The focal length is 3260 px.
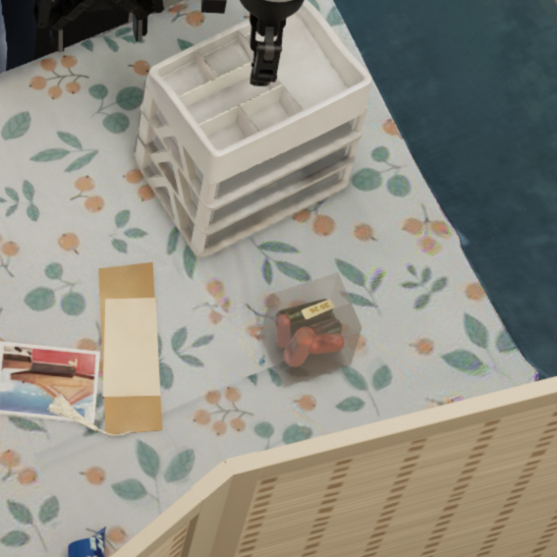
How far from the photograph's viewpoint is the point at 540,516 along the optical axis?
3114 millimetres

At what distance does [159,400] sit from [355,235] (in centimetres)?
32.7

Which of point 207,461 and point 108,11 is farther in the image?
point 108,11

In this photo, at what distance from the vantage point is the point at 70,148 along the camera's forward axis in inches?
154.63

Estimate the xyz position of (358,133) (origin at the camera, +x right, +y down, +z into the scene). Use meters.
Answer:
(0.093, -0.171, 3.831)

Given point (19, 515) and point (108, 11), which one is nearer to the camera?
point (19, 515)

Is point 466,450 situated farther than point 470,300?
No

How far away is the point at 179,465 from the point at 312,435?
16.1 centimetres

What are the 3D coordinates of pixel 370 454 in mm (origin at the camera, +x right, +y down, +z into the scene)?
(79, 150, 2786)

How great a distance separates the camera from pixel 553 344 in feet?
12.740

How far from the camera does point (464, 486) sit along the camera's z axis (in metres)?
2.951

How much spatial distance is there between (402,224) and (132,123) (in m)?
0.350

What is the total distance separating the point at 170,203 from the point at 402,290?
0.296 meters

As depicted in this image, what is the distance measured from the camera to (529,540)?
317.9 centimetres

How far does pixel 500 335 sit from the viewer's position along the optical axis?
3878 millimetres

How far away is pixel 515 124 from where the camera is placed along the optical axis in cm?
401.4

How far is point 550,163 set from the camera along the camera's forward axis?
399.4cm
